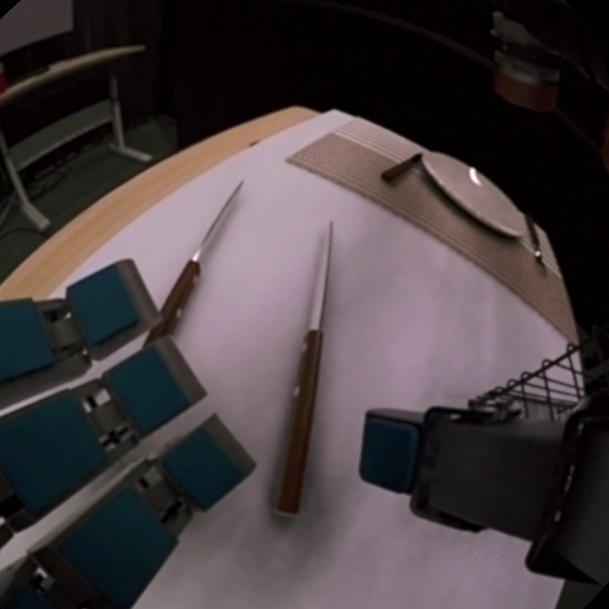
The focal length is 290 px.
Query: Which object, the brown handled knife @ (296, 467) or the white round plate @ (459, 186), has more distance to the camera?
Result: the white round plate
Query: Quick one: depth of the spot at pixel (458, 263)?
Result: 26.8 centimetres
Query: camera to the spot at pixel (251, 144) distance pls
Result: 35.6 centimetres
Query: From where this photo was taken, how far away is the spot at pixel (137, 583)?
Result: 3.8 centimetres
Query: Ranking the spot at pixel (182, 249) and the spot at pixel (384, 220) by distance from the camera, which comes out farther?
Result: the spot at pixel (384, 220)
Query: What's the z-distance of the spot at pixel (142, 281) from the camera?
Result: 8.7 centimetres
